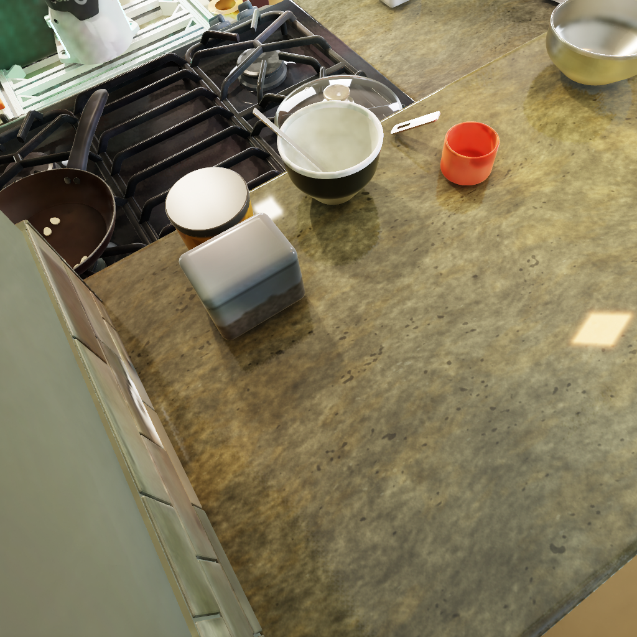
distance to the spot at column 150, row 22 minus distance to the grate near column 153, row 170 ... 0.488 meters
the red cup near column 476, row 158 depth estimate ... 0.489 meters
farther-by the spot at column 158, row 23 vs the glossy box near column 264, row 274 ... 0.735 meters
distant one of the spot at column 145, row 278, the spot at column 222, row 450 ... the spot at column 145, row 278
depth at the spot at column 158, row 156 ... 0.847 meters
